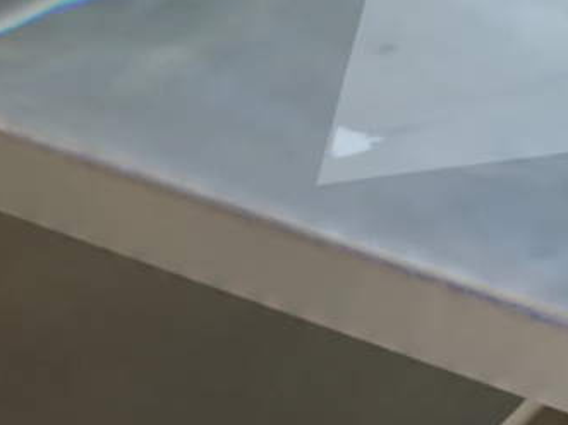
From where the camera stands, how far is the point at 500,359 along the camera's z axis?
3.509 feet

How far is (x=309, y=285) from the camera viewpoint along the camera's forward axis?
3.638 feet

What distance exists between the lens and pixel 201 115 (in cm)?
114.8

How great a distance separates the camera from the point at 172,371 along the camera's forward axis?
2.09 metres

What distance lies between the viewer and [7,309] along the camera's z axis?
2.17 meters

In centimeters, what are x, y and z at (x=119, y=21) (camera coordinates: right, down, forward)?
(-5.5, -6.4, 119.8)

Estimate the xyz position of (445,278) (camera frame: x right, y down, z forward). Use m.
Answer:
(0.048, 0.020, 1.064)

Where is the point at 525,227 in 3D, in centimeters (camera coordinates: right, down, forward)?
(7.2, 0.4, 107.2)

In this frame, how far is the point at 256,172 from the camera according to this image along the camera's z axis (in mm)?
1119

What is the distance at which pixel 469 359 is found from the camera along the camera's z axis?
108.0 centimetres

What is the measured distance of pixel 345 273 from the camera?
1093 mm

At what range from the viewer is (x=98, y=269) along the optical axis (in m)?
2.18
